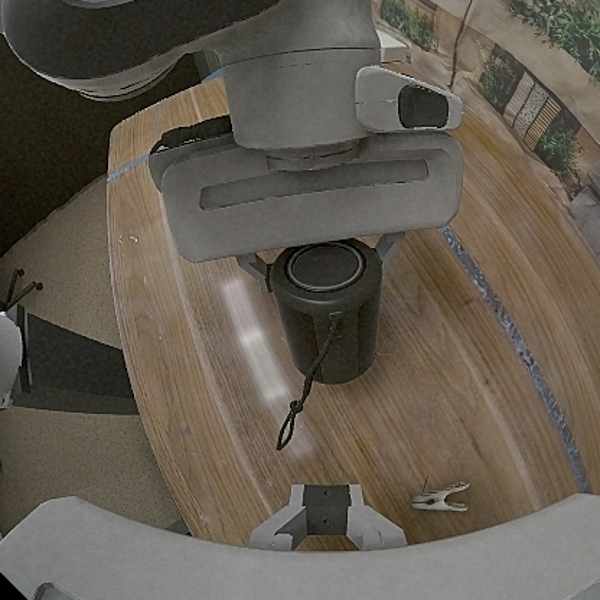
Question: what depth is the gray clothespin @ (x=431, y=499) at
Answer: 9.8 in.

Question: The spot at (x=250, y=296) or the spot at (x=260, y=170): which one is farther away from the camera?
Answer: The spot at (x=250, y=296).

Question: From where this photo was taken, how far away is the spot at (x=540, y=108)?
Answer: 11.6 in.

Question: I'm trying to figure out how much farther back the spot at (x=540, y=266) is than the spot at (x=240, y=45). Any idea?
Answer: 9.4 in.

Question: What distance separates the spot at (x=550, y=498) from the camera?
Answer: 8.9 in.

Question: How far does the camera sit from the spot at (x=305, y=22)?
Answer: 3.3 in.

